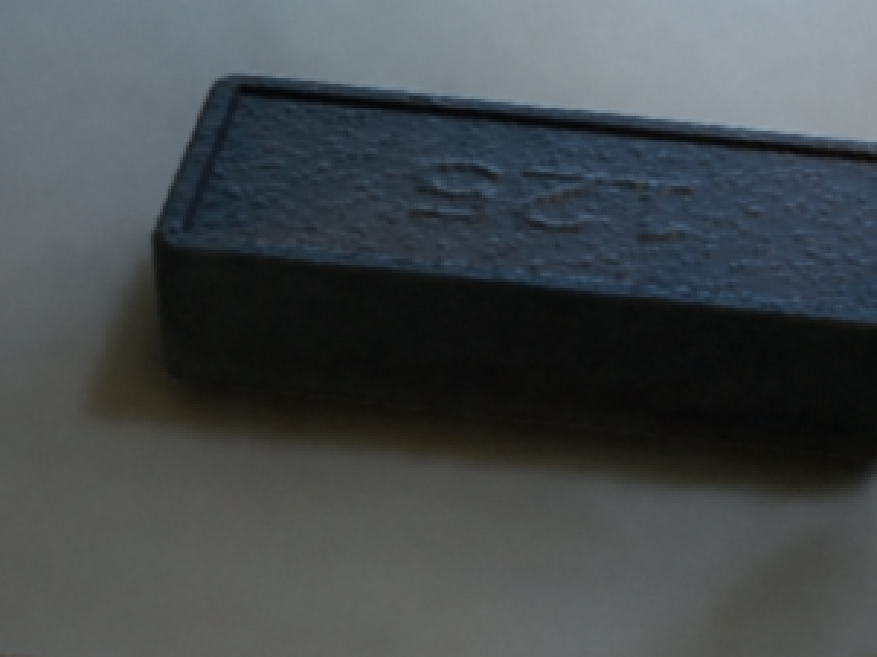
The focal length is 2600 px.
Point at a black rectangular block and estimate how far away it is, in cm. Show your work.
Location: (309, 213)
Endpoints: (522, 421), (557, 107)
Size in pixels = sqrt((557 - 522)^2 + (421 - 107)^2) = 316 px
Physical size: about 5.6 cm
Depth = focal length * physical size / size in pixels = 2600 * 5.6 / 316 = 46.1 cm
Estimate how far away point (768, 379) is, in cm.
41.9
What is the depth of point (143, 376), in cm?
43.5
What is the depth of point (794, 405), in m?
0.422
